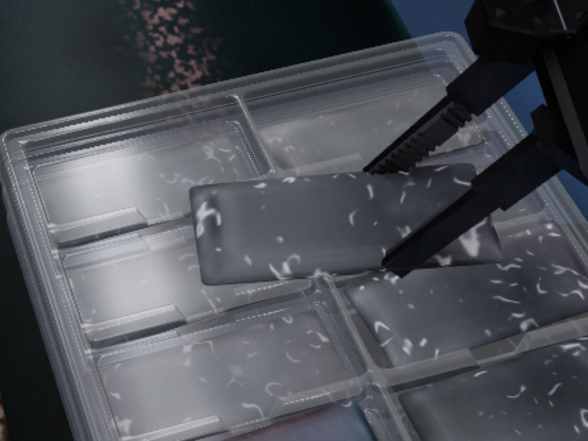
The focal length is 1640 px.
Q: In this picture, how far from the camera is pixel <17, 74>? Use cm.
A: 110.5cm
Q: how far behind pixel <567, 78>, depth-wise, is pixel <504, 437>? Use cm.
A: 15.7cm
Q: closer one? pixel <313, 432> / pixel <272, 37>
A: Pixel <313, 432>
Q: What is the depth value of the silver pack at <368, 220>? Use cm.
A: 72.0cm
